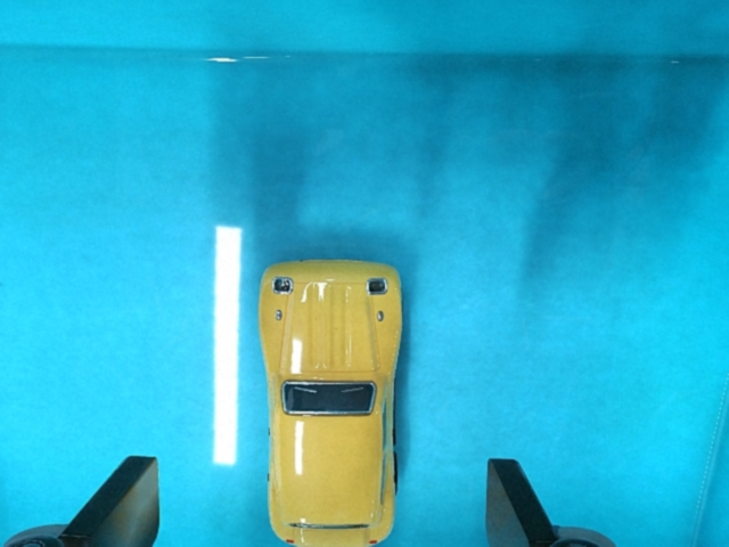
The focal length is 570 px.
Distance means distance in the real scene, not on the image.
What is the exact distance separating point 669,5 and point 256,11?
0.287ft

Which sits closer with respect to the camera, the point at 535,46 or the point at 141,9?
the point at 141,9

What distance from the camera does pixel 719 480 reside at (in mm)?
223

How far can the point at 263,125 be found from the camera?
0.189 meters

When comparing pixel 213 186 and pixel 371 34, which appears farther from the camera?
pixel 213 186

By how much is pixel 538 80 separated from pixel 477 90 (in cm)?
1.9

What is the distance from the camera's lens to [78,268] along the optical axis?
0.665 feet

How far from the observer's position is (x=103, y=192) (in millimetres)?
195

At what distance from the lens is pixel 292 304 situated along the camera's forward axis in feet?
0.594

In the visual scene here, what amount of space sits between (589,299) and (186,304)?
14.5 centimetres

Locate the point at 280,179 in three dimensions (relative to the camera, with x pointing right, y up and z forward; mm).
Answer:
(-28, 32, 193)

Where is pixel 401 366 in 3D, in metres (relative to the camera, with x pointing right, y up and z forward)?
(0.014, -0.035, 0.213)

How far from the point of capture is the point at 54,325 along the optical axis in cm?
20.9

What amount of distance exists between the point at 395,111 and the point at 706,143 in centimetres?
10.3

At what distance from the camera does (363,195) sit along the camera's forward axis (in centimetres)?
19.5

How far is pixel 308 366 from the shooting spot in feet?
0.604

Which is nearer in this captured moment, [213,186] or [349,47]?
[349,47]
